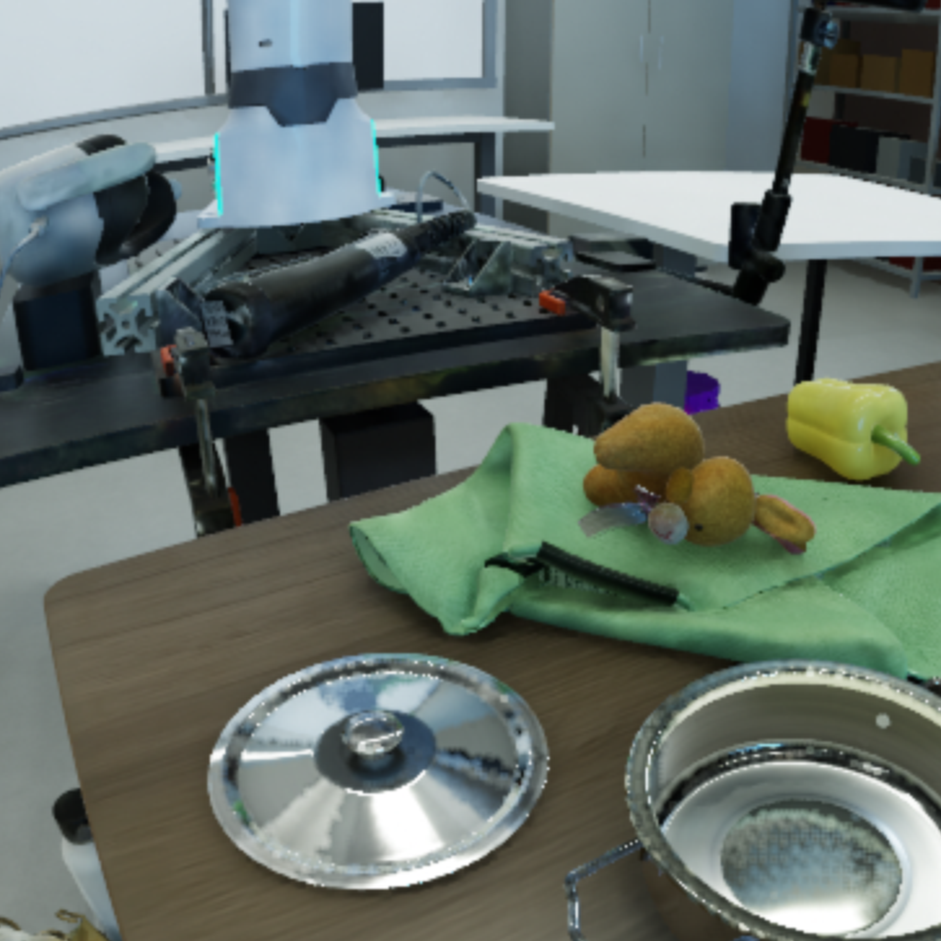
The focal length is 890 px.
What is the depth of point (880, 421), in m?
0.41
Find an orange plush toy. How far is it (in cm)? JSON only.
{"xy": [708, 511], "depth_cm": 31.0}
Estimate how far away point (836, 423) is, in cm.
40.8
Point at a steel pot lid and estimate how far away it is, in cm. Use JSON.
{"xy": [340, 755], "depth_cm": 23.9}
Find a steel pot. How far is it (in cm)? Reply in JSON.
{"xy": [804, 771], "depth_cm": 24.5}
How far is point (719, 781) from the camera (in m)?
0.24
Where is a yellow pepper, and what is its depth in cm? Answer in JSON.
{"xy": [841, 418], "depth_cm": 40.5}
